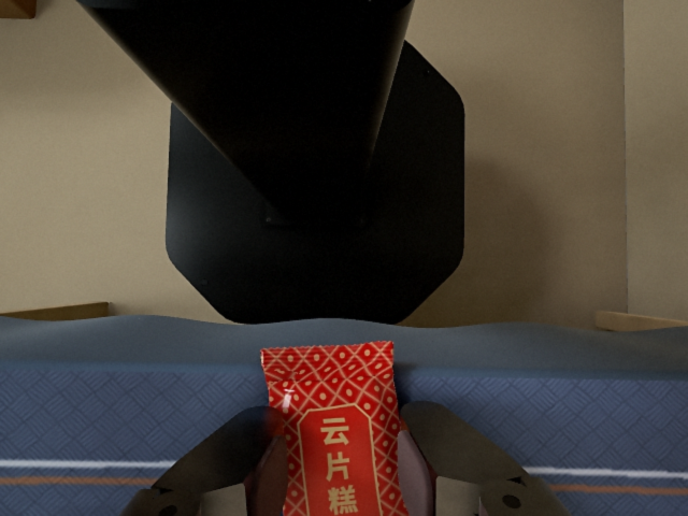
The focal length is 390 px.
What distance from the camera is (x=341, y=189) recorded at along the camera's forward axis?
459mm

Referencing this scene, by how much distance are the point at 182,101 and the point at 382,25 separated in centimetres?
13.5

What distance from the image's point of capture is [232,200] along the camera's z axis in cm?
67.1

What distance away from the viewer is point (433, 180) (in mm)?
678

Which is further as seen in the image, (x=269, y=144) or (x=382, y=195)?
(x=382, y=195)

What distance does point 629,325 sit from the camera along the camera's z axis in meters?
0.823

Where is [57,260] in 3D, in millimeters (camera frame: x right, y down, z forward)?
(-687, 6, 923)

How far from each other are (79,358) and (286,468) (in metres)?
0.114

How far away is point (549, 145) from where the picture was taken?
0.954m

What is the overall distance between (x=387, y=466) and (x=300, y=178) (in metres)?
0.307

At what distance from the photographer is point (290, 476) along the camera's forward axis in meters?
0.168

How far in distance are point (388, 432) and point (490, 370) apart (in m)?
0.057

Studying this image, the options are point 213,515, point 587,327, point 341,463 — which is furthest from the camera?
point 587,327

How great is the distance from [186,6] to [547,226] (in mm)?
972

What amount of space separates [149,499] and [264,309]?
554 mm

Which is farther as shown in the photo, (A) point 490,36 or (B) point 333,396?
(A) point 490,36

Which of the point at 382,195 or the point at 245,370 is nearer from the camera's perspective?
the point at 245,370

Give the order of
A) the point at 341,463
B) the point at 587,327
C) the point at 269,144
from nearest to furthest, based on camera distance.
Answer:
the point at 341,463 < the point at 269,144 < the point at 587,327

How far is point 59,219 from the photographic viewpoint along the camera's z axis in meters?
0.928

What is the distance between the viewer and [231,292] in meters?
0.664

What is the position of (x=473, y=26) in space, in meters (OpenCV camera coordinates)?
(0.325, -0.581, 0.966)

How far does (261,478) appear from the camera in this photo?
131 mm

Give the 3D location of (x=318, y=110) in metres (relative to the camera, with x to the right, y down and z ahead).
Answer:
(-0.016, -0.092, 0.240)
